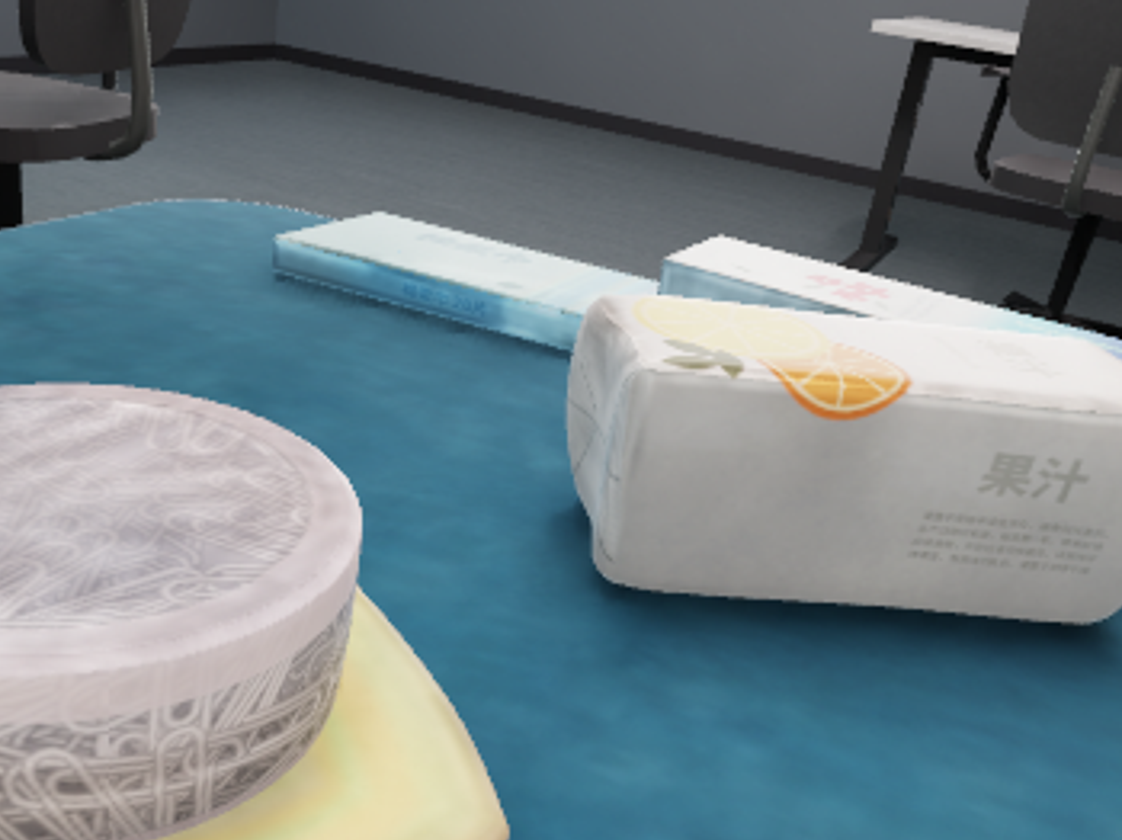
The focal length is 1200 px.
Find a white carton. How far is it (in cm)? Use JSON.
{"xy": [710, 434], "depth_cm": 24.8}
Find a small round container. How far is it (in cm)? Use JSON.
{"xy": [8, 825], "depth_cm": 10.6}
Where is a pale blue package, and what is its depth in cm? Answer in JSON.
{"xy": [552, 290], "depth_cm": 42.5}
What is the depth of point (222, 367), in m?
0.36
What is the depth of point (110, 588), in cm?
11.1
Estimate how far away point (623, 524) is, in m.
0.26
